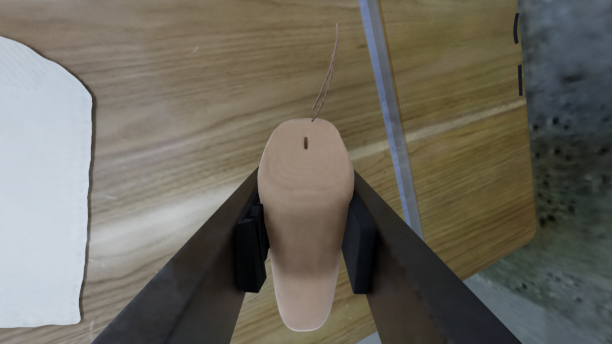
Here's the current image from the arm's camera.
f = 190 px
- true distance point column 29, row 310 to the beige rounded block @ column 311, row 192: 250 millimetres.
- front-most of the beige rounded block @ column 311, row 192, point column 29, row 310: The beige rounded block @ column 311, row 192.
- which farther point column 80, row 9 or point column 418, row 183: Point column 418, row 183.
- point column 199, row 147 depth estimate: 163 millimetres.
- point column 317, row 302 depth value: 67 millimetres.
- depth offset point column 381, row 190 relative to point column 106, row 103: 72 millimetres.
